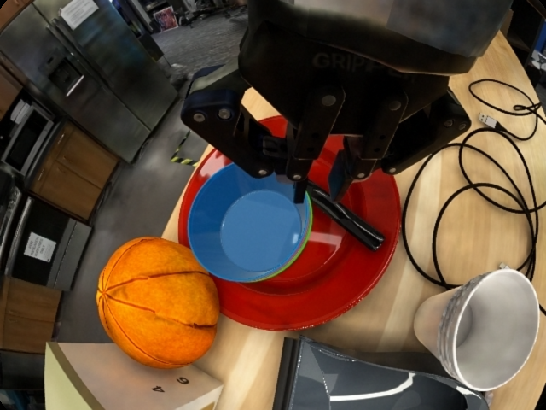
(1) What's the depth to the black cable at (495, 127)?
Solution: approximately 21.5 cm
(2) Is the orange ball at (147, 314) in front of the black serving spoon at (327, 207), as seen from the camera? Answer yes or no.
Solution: yes
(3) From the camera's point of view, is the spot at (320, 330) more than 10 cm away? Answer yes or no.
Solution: yes
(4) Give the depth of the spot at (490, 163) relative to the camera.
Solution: approximately 20.9 cm
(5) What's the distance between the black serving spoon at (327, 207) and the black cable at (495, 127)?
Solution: approximately 29.8 cm
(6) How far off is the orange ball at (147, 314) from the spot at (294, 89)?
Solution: approximately 18.6 cm
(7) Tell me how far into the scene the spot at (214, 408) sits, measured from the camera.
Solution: approximately 19.2 cm
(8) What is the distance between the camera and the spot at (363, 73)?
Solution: approximately 6.5 cm
